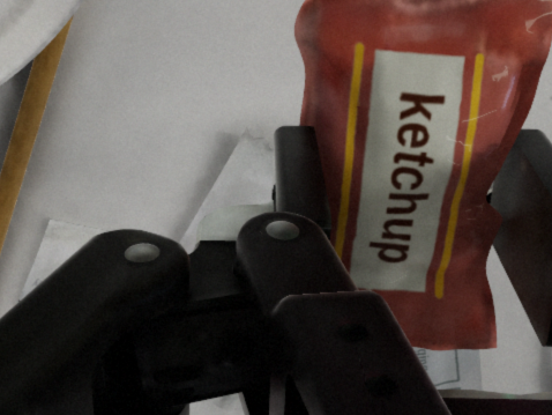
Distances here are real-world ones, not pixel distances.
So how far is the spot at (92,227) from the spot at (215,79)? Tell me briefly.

roughly 2.3 inches

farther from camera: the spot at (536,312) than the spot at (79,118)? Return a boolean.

false

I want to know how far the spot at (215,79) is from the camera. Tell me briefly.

Approximately 10.4 inches.

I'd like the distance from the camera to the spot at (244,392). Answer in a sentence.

Its depth is about 5.2 inches.

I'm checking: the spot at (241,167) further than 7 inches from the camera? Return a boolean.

true

